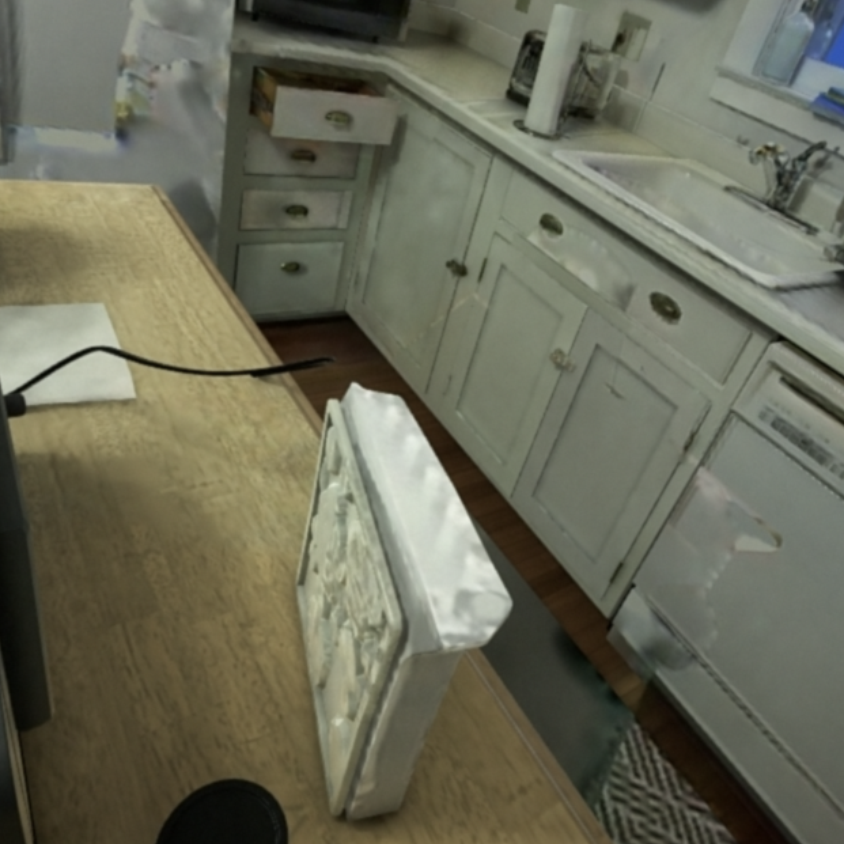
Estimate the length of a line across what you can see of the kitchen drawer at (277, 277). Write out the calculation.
Physical size: about 34.7 cm
Edges: (233, 279), (338, 276)
Apparent size = sqrt((338 - 233)^2 + (279 - 276)^2) = 105 px
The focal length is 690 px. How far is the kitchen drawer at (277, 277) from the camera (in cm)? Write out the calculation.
Depth = focal length * physical size / apparent size = 690 * 34.7 / 105 = 228.0 cm
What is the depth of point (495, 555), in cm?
174.2
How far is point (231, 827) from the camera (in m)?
0.250
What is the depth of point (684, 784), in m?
1.371
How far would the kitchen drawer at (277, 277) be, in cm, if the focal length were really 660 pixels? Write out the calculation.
Depth = focal length * physical size / apparent size = 660 * 34.7 / 105 = 218.1 cm
